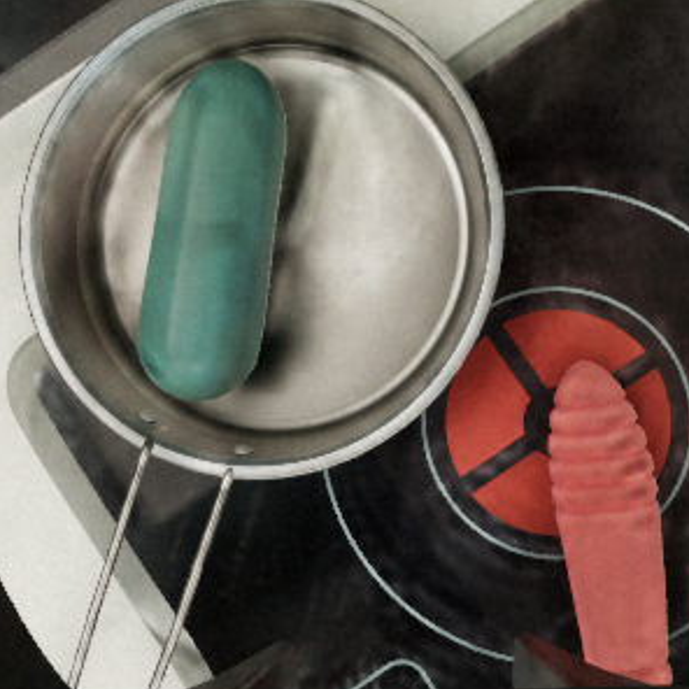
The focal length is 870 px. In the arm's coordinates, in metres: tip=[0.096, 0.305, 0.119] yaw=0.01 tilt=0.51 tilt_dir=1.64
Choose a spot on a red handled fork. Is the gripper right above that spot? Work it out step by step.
Red handled fork: pixel (599, 438)
Going straight down, the gripper lands at: (410, 578)
Offset right in the picture ≈ 0.040 m
Offset up in the picture ≈ 0.033 m
Picture right, in the arm's axes = (cos(yaw), sin(yaw)) = (cos(0.01), sin(0.01)) = (1.000, 0.010)
Picture up, in the arm's axes = (-sin(yaw), cos(yaw)) = (-0.010, 1.000)
Move = offset right · picture right + offset up · picture up = 0.040 · (1.000, 0.010) + 0.033 · (-0.010, 1.000) = (0.040, 0.033) m
Target = tip + move = (0.096, 0.305) + (0.040, 0.033) = (0.136, 0.338) m
Distance to move = √(0.040² + 0.033²) = 0.052 m
Lined up (within 0.02 m)? 0.052 ≥ 0.02, so no
